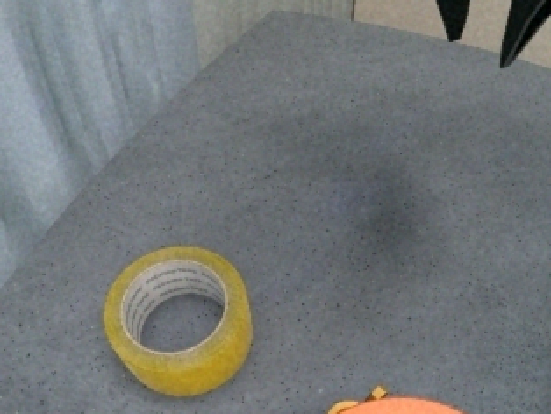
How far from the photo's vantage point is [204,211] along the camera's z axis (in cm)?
42.8

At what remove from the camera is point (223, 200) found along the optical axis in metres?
0.437

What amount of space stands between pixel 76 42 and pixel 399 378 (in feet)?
1.485

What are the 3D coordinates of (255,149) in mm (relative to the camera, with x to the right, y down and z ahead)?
(-23, -64, 490)

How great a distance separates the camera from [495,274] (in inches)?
14.18

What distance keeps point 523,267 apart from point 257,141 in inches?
12.53

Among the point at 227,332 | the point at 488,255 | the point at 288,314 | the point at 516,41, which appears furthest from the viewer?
the point at 488,255

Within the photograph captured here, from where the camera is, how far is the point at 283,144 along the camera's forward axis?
495 mm

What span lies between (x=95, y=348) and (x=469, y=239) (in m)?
0.350

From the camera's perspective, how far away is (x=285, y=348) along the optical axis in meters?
0.324

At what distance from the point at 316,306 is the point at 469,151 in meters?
0.277

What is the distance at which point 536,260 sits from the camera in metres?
0.368

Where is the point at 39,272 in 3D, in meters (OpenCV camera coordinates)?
(-0.230, 0.062, 0.380)

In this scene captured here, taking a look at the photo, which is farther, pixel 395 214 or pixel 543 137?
pixel 543 137

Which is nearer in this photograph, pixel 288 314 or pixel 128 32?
pixel 288 314

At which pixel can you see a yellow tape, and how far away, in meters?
[125,299], 0.307 meters

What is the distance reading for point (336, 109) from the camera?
54.2cm

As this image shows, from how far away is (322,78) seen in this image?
599 mm
